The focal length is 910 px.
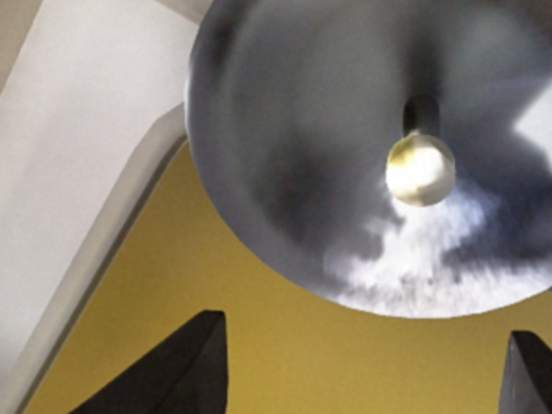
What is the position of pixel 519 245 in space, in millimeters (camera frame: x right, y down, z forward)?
(42, 7, 154)

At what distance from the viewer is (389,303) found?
162mm

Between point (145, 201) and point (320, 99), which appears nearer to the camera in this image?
point (320, 99)

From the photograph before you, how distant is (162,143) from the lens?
16.6cm

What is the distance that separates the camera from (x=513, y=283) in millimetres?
156

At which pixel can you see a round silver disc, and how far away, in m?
(490, 80), 0.144 m

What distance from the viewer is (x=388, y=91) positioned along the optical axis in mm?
148

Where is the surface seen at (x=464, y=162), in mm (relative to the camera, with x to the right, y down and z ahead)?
(32, -8, 153)

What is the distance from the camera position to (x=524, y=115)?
14.6 centimetres

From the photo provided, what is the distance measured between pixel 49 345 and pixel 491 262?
9.5 cm

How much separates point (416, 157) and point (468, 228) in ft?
0.11

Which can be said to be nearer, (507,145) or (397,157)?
(397,157)

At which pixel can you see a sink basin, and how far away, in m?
(134, 190), 0.172 m

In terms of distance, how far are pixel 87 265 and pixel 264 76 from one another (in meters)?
0.06

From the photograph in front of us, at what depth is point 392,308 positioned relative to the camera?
0.533 ft

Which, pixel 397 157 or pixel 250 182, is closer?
pixel 397 157

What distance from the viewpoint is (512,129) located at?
148 millimetres

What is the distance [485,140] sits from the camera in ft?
0.49
